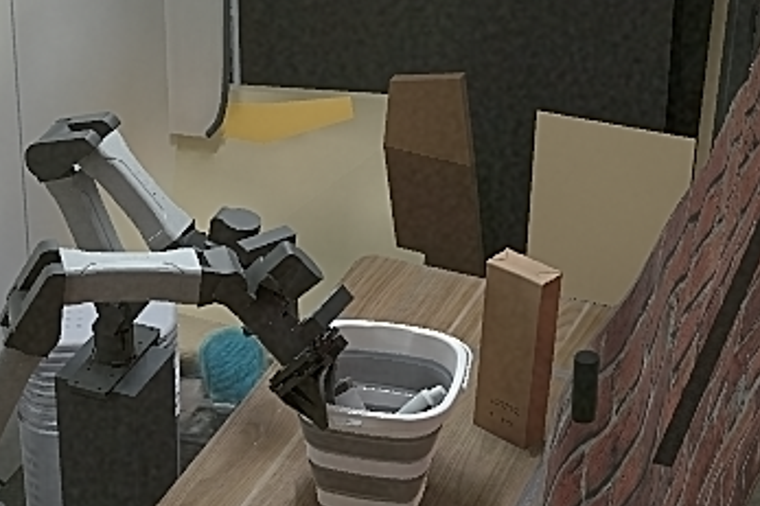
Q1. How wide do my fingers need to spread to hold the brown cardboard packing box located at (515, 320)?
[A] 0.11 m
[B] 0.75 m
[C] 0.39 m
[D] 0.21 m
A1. A

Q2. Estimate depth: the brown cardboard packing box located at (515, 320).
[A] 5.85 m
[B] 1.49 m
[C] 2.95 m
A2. C

